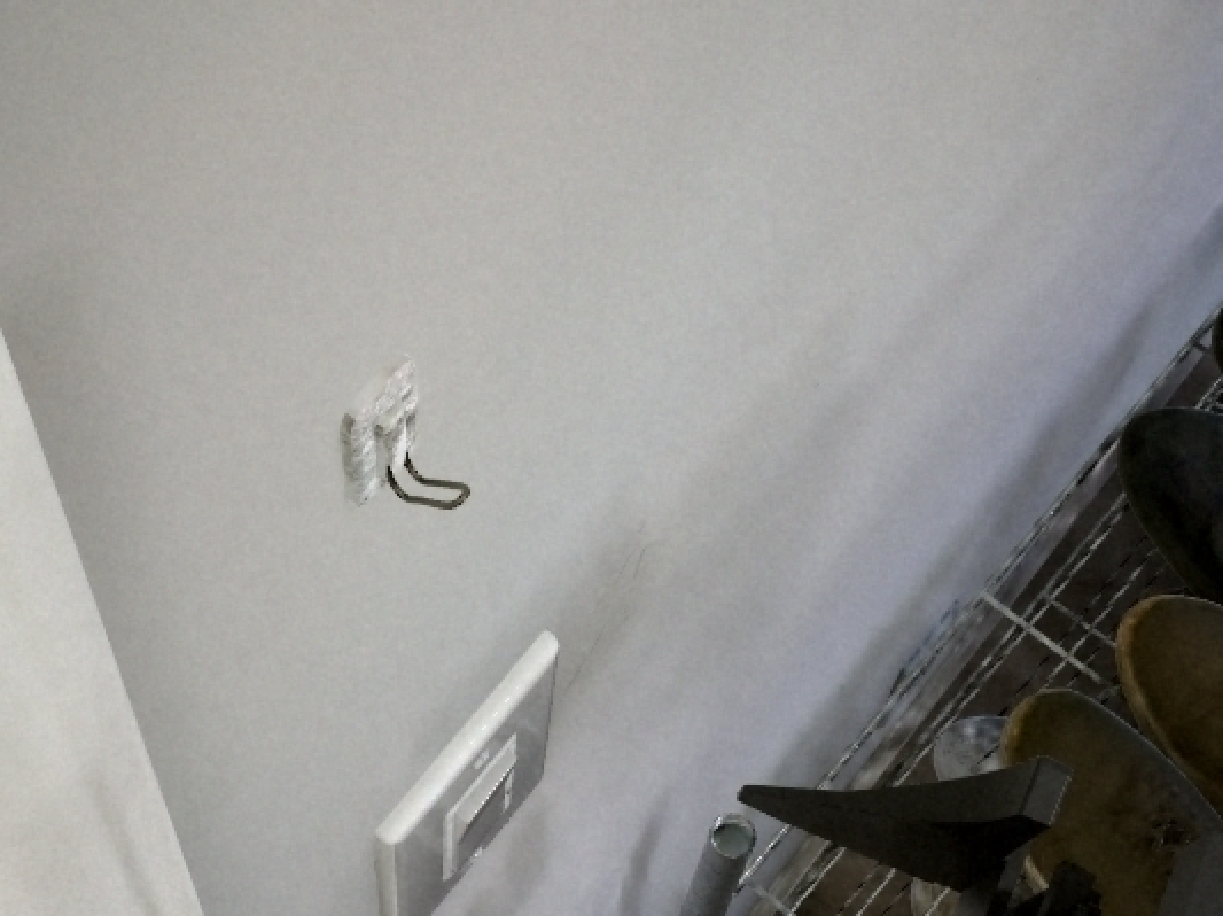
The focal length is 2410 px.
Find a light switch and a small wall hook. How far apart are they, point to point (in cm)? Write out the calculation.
Light switch: at (398, 857), depth: about 69.4 cm
Small wall hook: at (386, 430), depth: about 46.2 cm
Offset across the image: about 12.1 cm
Depth offset = 69.4 - 46.2 = 23.2 cm
Distance = sqrt(offset across the image^2 + depth offset^2) = sqrt(12.1^2 + 23.2^2) = 26.2 cm
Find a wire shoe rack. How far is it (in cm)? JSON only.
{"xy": [930, 655], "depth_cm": 148.5}
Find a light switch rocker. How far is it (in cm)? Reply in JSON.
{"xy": [489, 793], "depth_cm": 71.8}
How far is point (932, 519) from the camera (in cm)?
138.2
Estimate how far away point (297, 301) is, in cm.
40.2
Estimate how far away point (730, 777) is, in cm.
132.2
